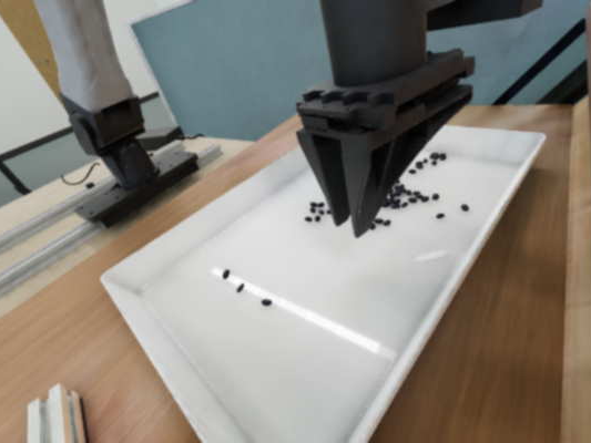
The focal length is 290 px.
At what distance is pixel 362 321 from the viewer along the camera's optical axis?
0.208 metres

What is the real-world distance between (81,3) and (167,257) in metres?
0.264

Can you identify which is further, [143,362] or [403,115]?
[143,362]

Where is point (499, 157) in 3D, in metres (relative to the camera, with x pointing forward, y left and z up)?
(0.318, -0.227, 0.071)

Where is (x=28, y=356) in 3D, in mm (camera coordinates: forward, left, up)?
(256, 238, -120)

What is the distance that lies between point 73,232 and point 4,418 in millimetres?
272

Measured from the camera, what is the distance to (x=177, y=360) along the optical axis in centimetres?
20.4

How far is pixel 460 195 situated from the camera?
29.2cm

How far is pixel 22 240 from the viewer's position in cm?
48.3

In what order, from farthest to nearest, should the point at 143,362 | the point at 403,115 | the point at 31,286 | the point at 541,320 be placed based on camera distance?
the point at 31,286, the point at 143,362, the point at 541,320, the point at 403,115

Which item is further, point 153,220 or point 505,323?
point 153,220

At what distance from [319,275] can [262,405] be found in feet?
0.353

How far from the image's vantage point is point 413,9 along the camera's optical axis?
14.6cm

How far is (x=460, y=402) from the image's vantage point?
0.160 m

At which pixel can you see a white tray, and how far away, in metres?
[230, 361], 0.206 metres

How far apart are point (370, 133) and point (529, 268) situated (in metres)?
0.169

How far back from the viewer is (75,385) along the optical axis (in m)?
0.222

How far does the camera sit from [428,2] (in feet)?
0.569
